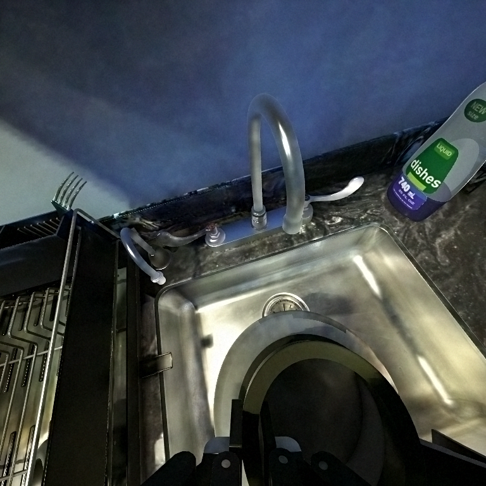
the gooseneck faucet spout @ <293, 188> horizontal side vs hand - Right.
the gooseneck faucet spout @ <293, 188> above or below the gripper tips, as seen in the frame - Above.
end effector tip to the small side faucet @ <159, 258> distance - 351 mm.
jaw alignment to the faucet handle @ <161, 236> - Left: 149 mm / up: 151 mm.
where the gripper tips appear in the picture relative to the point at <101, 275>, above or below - Below.
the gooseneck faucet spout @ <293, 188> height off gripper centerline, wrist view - Up: 167 mm.
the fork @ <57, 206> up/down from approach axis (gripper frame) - Up: 185 mm.
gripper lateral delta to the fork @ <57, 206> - Left: 273 mm.
